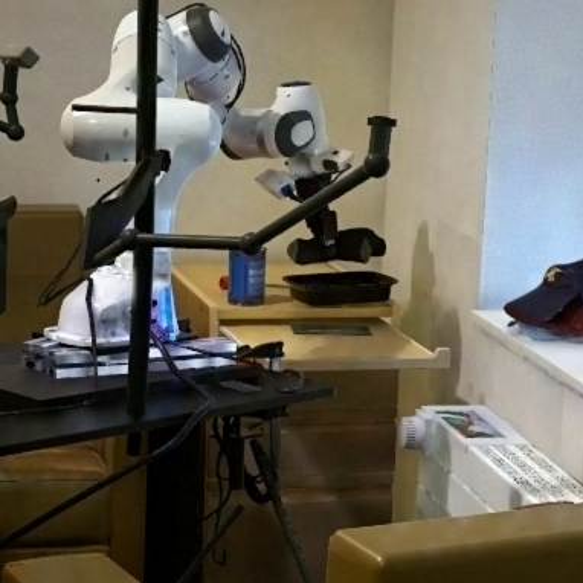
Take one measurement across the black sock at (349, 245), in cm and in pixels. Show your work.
Real size ≈ 20.3 cm
Endpoints: (287, 247), (385, 245)
Size in the image = √((385 - 287)² + (247 - 245)²) = 98 px
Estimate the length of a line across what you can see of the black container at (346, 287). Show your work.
Real size ≈ 21.0 cm
Endpoints: (290, 291), (393, 285)
Size in the image = √((393 - 290)² + (291 - 285)²) = 103 px
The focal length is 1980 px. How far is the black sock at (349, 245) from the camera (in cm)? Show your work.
Distance = focal length × real size / size in the image = 1980 × 20.3 / 98 = 410.1 cm
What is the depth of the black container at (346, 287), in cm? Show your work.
Distance = focal length × real size / size in the image = 1980 × 21.0 / 103 = 403.7 cm
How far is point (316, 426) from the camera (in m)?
4.01
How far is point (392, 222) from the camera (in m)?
4.46
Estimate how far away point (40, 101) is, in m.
4.27
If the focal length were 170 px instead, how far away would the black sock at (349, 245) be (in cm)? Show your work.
Distance = focal length × real size / size in the image = 170 × 20.3 / 98 = 35.2 cm
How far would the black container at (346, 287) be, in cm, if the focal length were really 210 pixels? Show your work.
Distance = focal length × real size / size in the image = 210 × 21.0 / 103 = 42.8 cm
